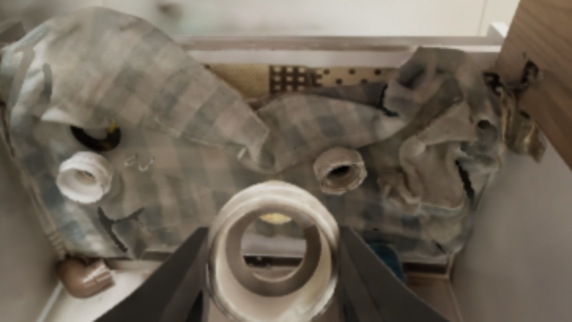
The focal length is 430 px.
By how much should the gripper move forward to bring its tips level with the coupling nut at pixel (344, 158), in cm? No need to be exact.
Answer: 26cm
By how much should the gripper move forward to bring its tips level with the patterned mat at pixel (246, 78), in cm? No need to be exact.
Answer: 30cm
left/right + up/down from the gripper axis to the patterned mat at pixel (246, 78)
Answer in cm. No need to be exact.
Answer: Left 3cm, down 7cm
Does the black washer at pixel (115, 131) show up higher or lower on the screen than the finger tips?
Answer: Higher
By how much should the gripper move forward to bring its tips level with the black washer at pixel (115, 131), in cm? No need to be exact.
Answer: 29cm
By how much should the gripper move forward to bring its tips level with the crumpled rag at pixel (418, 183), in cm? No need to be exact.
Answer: 27cm
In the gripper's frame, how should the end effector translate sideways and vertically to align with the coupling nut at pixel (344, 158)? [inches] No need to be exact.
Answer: Right 2in, down 5in
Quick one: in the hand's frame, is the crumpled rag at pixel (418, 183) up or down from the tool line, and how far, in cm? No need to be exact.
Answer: Down 18cm
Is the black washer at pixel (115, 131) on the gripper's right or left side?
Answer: Left
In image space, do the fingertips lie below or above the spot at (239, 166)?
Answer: Below
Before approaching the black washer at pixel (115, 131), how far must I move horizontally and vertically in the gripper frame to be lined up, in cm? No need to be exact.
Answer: Left 16cm, down 12cm
